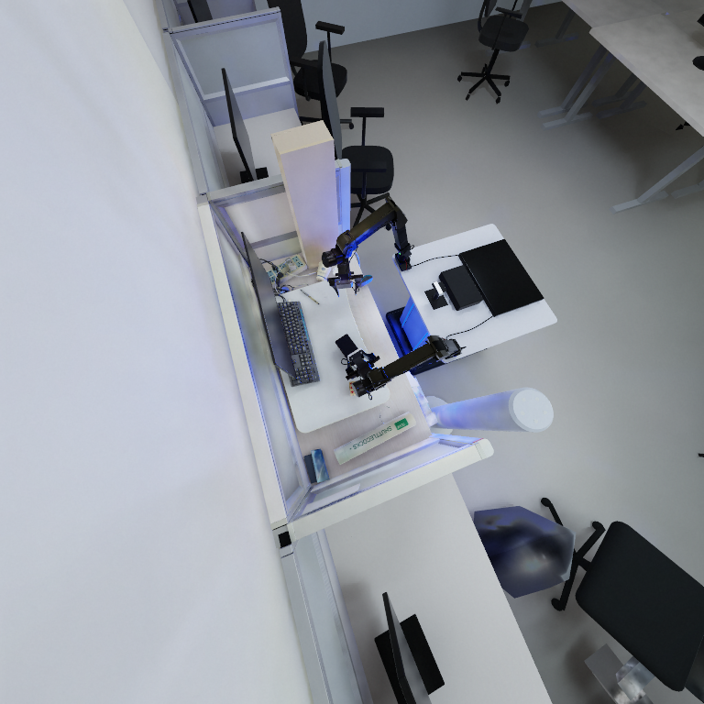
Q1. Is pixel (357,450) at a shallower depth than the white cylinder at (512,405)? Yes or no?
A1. no

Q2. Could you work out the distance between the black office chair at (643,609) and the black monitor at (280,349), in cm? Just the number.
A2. 204.0

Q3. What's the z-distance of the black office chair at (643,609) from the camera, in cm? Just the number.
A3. 114.1

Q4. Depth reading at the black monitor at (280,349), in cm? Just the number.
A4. 92.9

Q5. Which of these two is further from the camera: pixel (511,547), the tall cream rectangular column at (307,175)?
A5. pixel (511,547)

